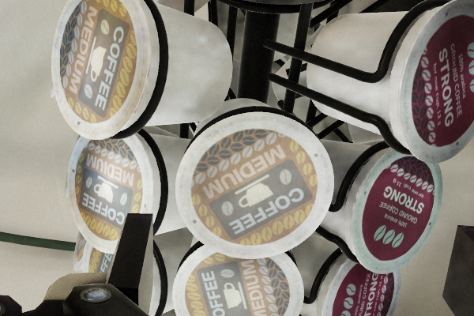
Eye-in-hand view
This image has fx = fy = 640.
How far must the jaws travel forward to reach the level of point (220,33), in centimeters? 6.8
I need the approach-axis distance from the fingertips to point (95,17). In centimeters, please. 4.9
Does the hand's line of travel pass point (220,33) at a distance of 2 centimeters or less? no
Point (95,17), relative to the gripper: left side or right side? left
